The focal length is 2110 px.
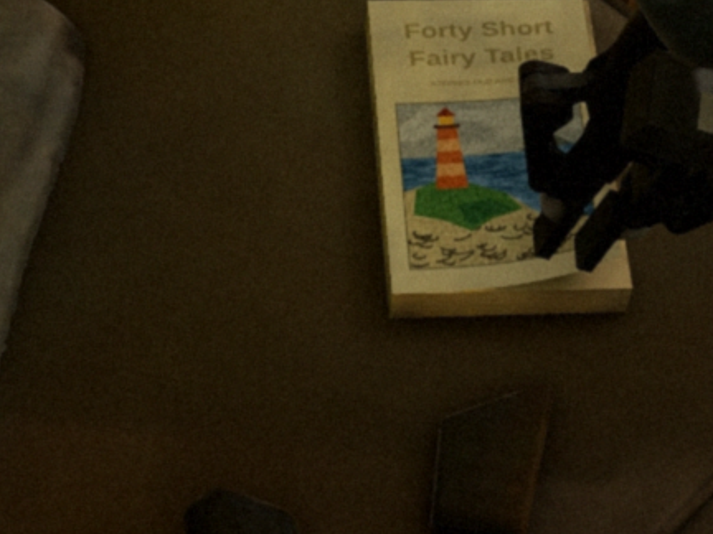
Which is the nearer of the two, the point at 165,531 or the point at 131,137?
the point at 165,531

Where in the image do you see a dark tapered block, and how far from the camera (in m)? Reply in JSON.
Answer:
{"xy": [469, 506], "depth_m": 1.027}

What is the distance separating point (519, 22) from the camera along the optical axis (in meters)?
1.185

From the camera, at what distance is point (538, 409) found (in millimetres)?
1060

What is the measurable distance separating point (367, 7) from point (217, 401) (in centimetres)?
25.9

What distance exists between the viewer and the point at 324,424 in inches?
41.96

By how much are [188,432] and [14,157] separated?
18.2 centimetres

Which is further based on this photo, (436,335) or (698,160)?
(436,335)

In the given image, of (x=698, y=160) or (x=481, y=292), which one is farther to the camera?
(x=481, y=292)

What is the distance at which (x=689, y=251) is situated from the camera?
1.136 m

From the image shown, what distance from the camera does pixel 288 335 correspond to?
1095 mm

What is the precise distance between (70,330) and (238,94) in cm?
17.7

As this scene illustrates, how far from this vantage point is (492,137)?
113.8 centimetres

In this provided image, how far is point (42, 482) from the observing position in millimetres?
1041

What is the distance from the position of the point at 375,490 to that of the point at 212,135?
0.235m

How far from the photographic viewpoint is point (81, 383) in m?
1.073

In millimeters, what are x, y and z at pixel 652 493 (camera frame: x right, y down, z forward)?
(150, 115, 1057)

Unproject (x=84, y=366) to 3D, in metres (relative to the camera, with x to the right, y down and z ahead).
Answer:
(-0.138, 0.051, 1.079)
